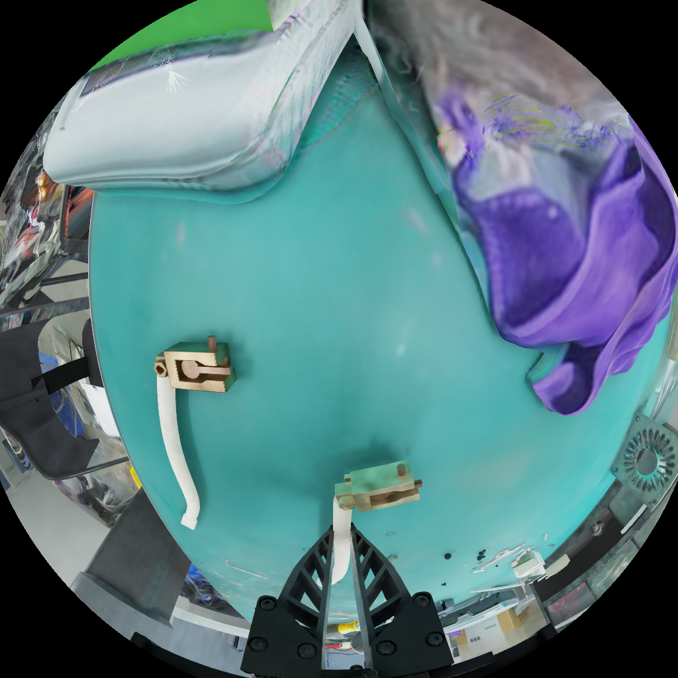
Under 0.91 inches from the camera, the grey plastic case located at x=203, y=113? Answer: no
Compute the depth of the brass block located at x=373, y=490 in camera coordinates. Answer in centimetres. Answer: 8.9
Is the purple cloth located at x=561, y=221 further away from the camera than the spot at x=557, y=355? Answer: no
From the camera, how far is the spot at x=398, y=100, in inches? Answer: 2.4
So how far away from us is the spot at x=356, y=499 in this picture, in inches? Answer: 3.6
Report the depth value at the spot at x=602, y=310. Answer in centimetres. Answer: 6.5
